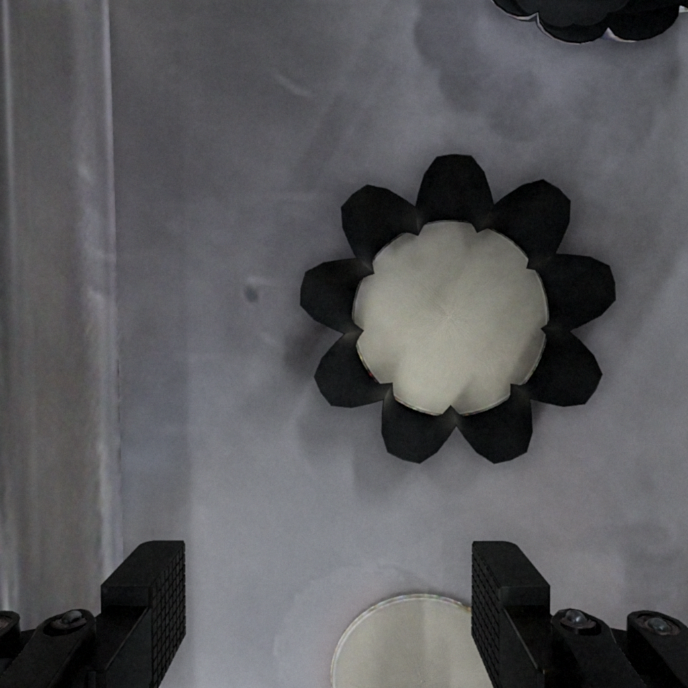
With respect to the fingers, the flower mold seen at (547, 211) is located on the right.
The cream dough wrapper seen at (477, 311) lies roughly seven centimetres from the fingertips.
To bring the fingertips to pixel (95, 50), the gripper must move six centimetres to the left, twelve centimetres up and five centimetres forward.
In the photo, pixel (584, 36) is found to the right of the gripper.
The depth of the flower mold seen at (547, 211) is twelve centimetres.
